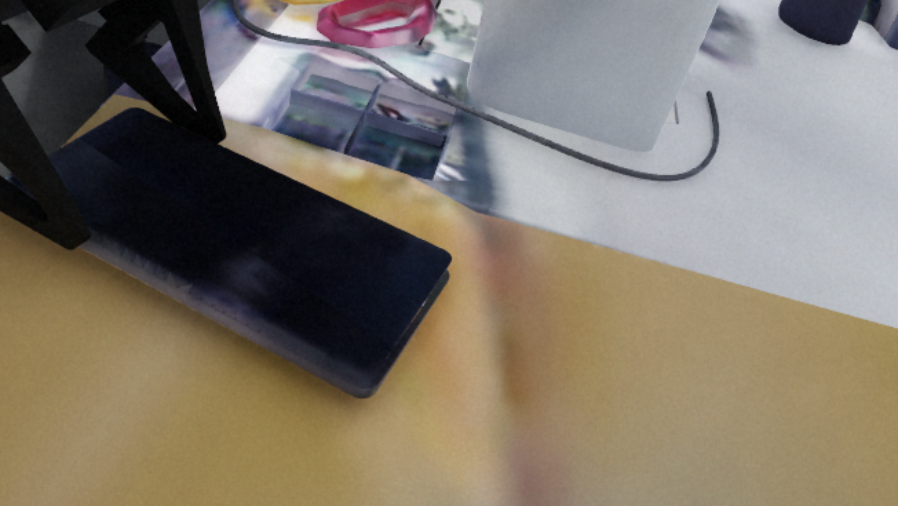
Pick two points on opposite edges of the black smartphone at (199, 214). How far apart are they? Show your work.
Physical span: about 17.1 cm
Edges: (69, 143), (415, 332)
Span in the image = sqrt((415 - 69)^2 + (332 - 143)^2) = 394 px
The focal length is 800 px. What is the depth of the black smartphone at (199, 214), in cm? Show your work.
Distance from the camera = focal length * physical span / span in the image = 800 * 17.1 / 394 = 34.7 cm
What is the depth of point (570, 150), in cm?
46.7
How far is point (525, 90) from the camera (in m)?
0.479
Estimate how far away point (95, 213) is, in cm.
31.6
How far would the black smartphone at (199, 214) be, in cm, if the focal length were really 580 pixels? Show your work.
Distance from the camera = focal length * physical span / span in the image = 580 * 17.1 / 394 = 25.2 cm
